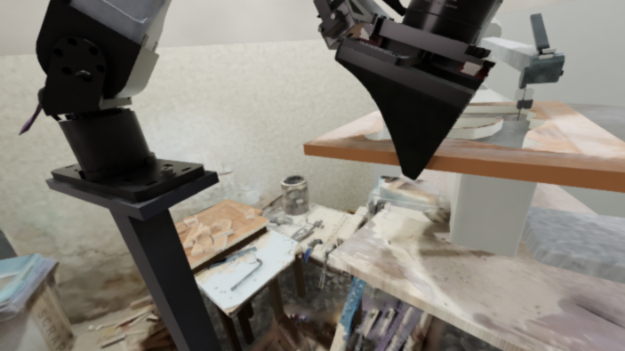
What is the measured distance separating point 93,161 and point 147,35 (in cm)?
13.1

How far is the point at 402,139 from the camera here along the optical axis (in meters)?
0.192

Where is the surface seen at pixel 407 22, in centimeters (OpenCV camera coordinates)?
(7.3, -11.7, 18.1)

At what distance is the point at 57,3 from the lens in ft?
0.595

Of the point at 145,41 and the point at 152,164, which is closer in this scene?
the point at 145,41

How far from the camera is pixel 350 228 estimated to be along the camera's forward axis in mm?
741

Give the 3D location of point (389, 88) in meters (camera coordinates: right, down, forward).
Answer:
(0.056, -0.063, 0.169)

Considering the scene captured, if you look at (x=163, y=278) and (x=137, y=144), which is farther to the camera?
(x=163, y=278)

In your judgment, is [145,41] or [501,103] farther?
[501,103]

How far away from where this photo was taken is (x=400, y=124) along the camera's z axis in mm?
184

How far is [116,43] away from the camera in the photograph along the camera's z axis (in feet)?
0.659

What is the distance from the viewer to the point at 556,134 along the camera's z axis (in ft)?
0.708

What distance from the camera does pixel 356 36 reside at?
0.245 m

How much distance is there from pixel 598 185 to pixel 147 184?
330 mm

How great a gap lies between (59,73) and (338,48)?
22.7 cm

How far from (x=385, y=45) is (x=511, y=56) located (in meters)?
0.352

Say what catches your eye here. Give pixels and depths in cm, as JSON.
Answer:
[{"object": "wooden frame panel", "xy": [561, 135], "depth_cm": 21.2}, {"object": "wooden board", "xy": [254, 225], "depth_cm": 73.1}]

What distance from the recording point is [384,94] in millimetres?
175
